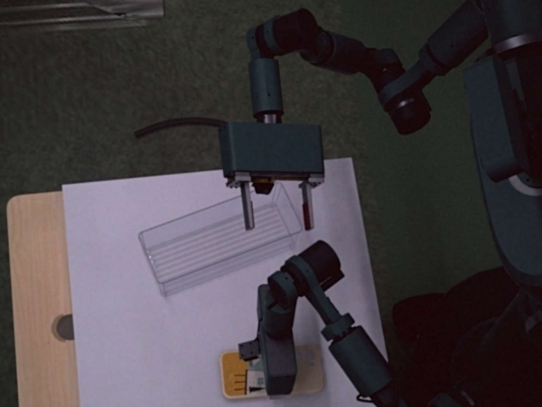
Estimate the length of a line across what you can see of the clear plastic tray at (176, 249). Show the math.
True size ≈ 26.0 cm
Opposite edges: (149, 265), (295, 210)
Apparent size = √((295 − 149)² + (265 − 210)²) = 156 px
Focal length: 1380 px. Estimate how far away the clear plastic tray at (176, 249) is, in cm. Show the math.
Distance = focal length × true size ÷ apparent size = 1380 × 26.0 ÷ 156 = 230.0 cm
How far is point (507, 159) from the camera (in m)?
1.61
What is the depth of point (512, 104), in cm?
166.7
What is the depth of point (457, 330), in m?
2.74
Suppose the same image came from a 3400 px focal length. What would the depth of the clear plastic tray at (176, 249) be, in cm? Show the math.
Distance = focal length × true size ÷ apparent size = 3400 × 26.0 ÷ 156 = 566.7 cm
